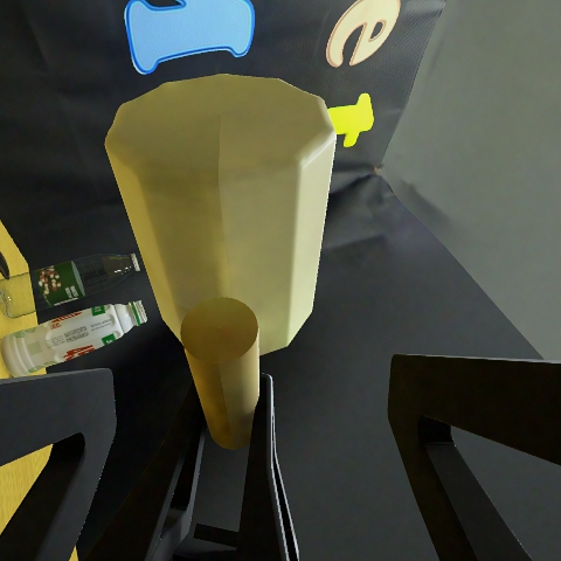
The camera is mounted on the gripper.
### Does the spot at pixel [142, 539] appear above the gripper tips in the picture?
No.

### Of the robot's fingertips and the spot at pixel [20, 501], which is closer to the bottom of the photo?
The spot at pixel [20, 501].

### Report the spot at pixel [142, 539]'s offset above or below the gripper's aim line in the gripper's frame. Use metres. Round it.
0.06 meters down.

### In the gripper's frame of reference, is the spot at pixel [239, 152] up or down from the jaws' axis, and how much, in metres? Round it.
0.05 meters up.

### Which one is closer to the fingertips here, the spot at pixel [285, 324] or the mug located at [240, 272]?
The mug located at [240, 272].

